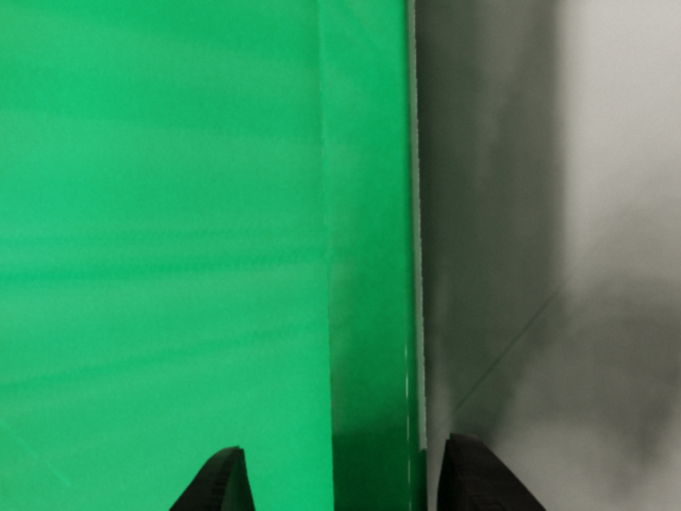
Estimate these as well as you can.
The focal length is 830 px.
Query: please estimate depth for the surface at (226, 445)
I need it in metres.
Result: approximately 0.160 metres
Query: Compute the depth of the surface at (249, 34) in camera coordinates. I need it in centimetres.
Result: approximately 15.1 centimetres
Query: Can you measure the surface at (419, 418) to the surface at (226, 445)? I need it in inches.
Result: approximately 2.7 inches
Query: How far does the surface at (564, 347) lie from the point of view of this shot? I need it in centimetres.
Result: approximately 12.4 centimetres
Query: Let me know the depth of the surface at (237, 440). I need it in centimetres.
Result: approximately 15.8 centimetres
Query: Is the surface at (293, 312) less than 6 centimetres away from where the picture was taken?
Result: no
